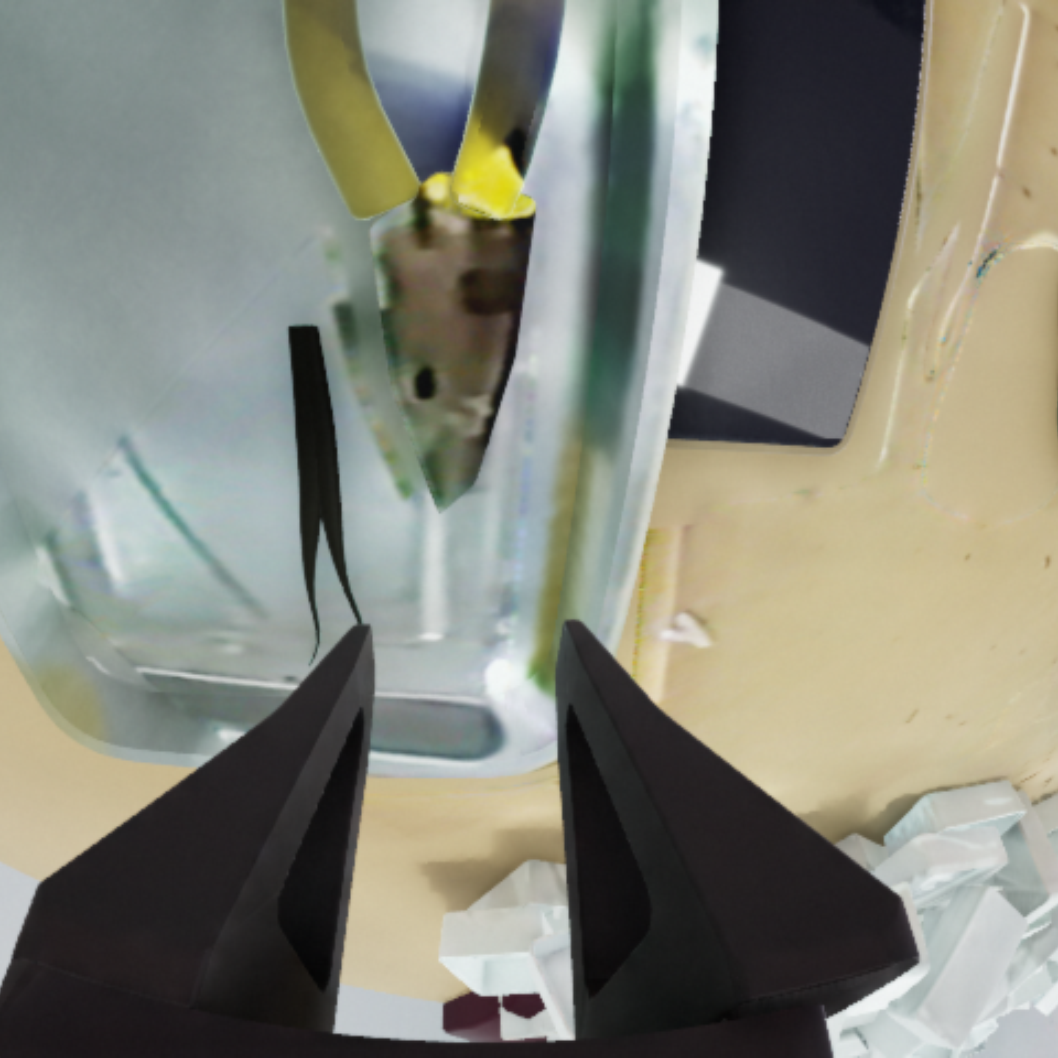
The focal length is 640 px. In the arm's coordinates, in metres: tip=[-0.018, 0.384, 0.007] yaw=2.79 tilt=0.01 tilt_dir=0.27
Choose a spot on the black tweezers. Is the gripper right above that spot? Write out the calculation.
Black tweezers: at (322, 494)
Where the gripper would land: (470, 480)
Error right in the image: about -0.040 m
Error up in the image: about -0.008 m
Image right, in the arm's axes = (cos(yaw), sin(yaw)) = (cos(2.79), sin(2.79)) = (-0.939, 0.344)
Image up, in the arm's axes = (-sin(yaw), cos(yaw)) = (-0.344, -0.939)
Move = error right * image right + error up * image up = -0.040 * (-0.939, 0.344) + (-0.008) * (-0.344, -0.939) = (0.040, -0.006) m
New position = tip + move = (-0.018, 0.384) + (0.040, -0.006) = (0.022, 0.378) m
Length of the move = sqrt(0.040^2 + (-0.006)^2) = 0.040 m
Lined up (within 0.02 m)? 0.040 >= 0.02, so no
